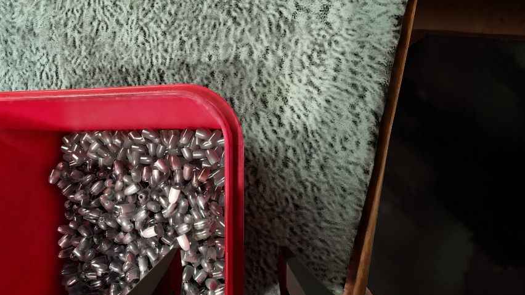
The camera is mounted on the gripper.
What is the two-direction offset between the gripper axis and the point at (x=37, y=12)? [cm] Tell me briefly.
You'd move 11.1 cm to the left and 9.7 cm up.

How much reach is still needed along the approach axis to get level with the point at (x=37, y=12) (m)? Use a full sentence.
Along the tool axis, the point at (x=37, y=12) sits beyond the tool tip by 0.088 m.

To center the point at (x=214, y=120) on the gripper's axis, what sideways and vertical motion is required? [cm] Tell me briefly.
Go 0.7 cm to the left and 5.0 cm up.

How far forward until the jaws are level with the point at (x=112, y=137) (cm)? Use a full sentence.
The fingertips would draw level with the point at (x=112, y=137) after a forward move of 4.8 cm.

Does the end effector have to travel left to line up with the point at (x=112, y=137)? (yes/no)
Yes

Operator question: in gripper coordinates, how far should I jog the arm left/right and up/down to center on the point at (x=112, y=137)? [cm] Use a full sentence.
The gripper should go 6.1 cm to the left and 3.4 cm up.

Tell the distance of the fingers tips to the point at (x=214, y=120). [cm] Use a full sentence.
The distance separating the point at (x=214, y=120) from the fingertips is 5.7 cm.

